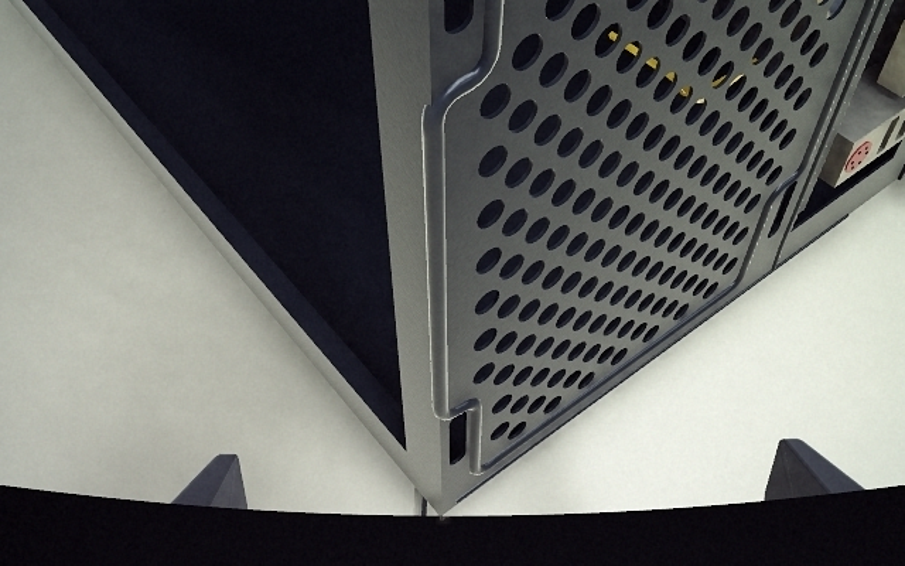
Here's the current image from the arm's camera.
What's the along-axis gap between the gripper tips and the spot at pixel (895, 132) in centimetres? Just the number.
=> 12.7
Verify: TCP axis passes within 5 centimeters of the spot at pixel (850, 238). True or false?
=> False.
Distance of the spot at pixel (164, 286) from the gripper fingertips in centimetres? Just the number.
=> 15.1
pointing line of jaws within 5 centimeters of the spot at pixel (895, 132)
True or false?
=> False.
